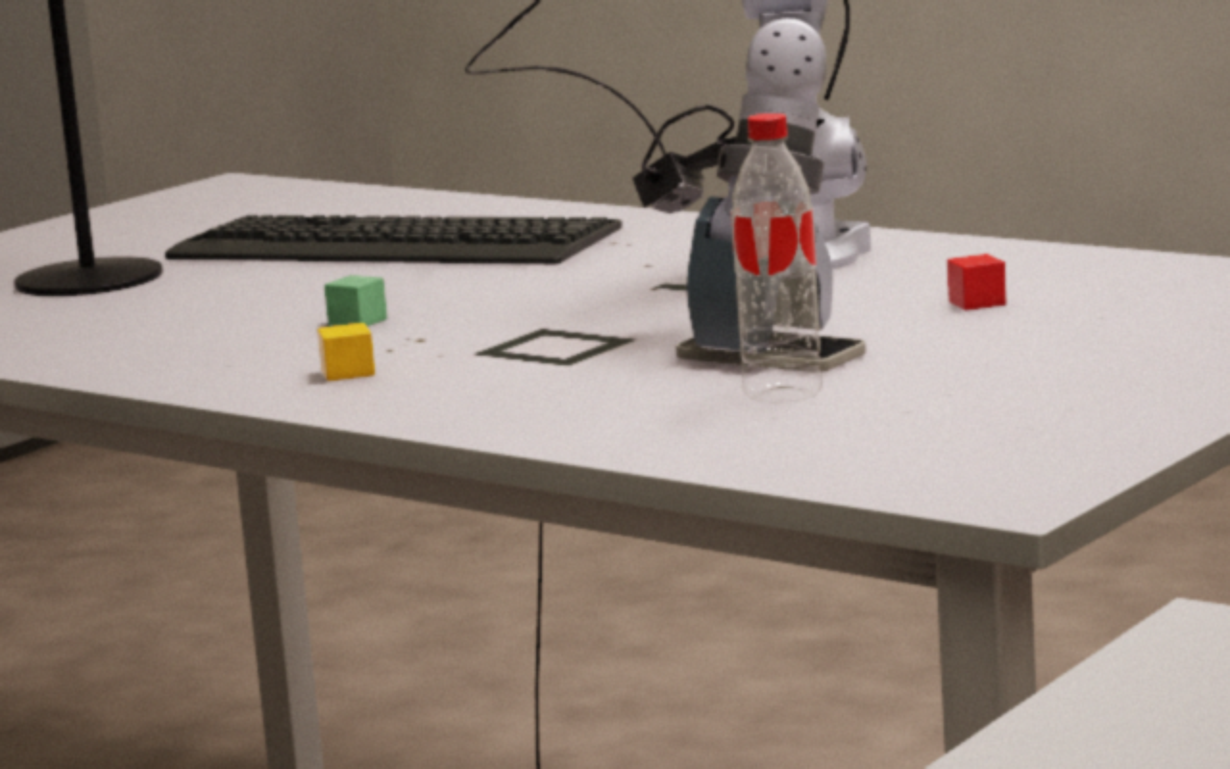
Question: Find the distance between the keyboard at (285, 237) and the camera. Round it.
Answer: 3.0 meters

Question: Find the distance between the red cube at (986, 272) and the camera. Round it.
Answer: 2.6 meters

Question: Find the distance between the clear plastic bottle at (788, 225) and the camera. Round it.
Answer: 2.3 meters

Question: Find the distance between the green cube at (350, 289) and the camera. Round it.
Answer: 2.7 meters

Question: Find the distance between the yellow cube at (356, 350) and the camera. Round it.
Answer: 2.5 meters

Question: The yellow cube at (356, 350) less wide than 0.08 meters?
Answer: yes

